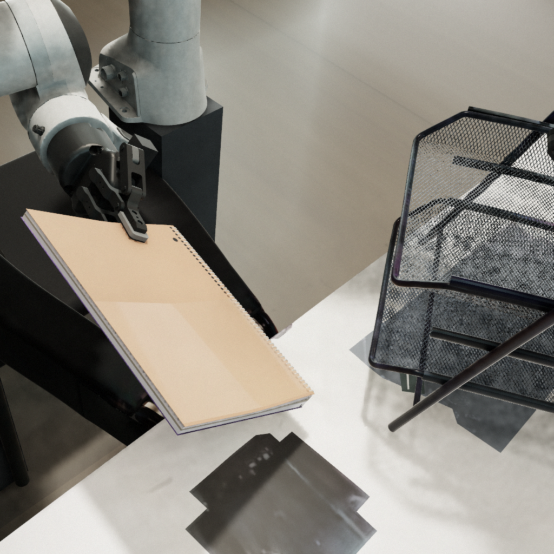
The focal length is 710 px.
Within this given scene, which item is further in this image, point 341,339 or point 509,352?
point 341,339

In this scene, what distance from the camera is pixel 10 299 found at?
3.358ft

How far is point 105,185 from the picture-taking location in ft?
2.477

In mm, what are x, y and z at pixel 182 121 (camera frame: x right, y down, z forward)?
(-159, -259, 1192)

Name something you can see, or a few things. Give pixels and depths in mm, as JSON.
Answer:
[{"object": "black mesh file tray", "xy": [547, 307], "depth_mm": 571}, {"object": "spiral notebook", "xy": [205, 342], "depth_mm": 660}]

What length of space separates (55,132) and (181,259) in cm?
21.2

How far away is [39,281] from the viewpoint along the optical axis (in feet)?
3.978

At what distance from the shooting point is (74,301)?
1.195m

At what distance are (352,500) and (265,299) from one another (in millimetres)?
1169

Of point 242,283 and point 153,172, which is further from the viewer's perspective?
point 153,172

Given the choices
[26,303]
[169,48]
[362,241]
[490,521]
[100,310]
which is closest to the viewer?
[100,310]

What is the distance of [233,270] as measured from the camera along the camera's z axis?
1.135 metres

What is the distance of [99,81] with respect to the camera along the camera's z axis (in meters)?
1.238

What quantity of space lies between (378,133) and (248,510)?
75.11 inches

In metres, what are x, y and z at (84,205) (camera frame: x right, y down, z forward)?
(-0.208, -0.078, 0.773)

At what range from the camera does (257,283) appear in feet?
6.157

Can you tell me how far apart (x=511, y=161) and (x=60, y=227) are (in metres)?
0.487

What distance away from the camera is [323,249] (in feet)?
6.535
